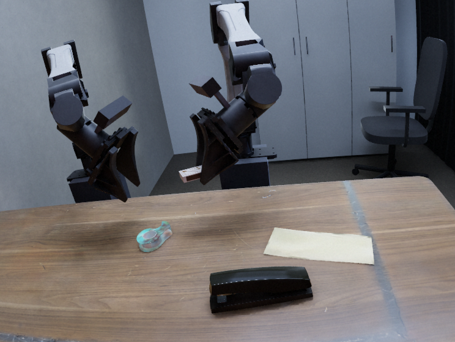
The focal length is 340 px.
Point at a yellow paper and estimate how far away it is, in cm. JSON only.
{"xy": [344, 247], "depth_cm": 58.9}
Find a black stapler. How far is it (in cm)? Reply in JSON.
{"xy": [277, 282], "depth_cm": 48.1}
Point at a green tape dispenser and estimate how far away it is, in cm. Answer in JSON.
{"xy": [150, 243], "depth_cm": 64.5}
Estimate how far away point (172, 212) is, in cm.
77.2
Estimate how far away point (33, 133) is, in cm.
139.2
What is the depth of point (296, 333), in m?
0.447
